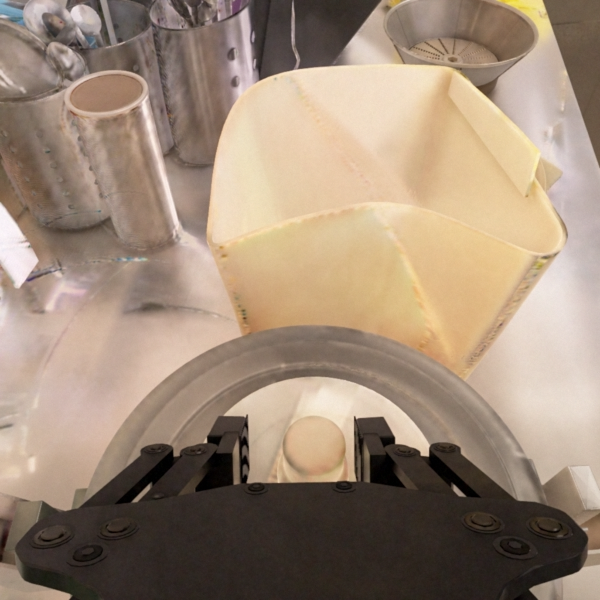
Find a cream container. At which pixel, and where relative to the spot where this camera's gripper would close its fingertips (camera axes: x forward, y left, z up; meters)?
[306, 225], offset (0.094, -0.003, 0.076)

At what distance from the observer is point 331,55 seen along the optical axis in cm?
62.1

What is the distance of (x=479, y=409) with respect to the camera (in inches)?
8.70

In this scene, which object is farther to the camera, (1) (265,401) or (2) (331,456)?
(1) (265,401)

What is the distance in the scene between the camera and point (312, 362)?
0.23 meters

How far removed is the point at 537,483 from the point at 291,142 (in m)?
0.25

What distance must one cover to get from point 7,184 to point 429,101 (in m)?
0.40

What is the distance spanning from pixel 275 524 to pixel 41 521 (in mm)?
40

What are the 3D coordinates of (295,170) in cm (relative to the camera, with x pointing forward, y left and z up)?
(37.7, 0.3, 9.1)

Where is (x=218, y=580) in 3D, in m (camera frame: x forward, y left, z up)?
(0.075, 0.011, -0.039)

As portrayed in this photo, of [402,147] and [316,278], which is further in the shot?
[402,147]

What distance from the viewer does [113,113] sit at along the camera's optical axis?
39.6cm

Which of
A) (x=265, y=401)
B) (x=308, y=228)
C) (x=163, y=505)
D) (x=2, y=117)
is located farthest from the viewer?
(x=2, y=117)

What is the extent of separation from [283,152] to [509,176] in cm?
14.7

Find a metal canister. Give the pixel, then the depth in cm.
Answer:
(102, 103), 40.6 cm

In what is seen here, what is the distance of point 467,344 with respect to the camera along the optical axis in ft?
1.05

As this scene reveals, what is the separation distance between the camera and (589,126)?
1428 mm

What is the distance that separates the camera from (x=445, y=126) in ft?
1.14

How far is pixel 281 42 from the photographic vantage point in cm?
61.8
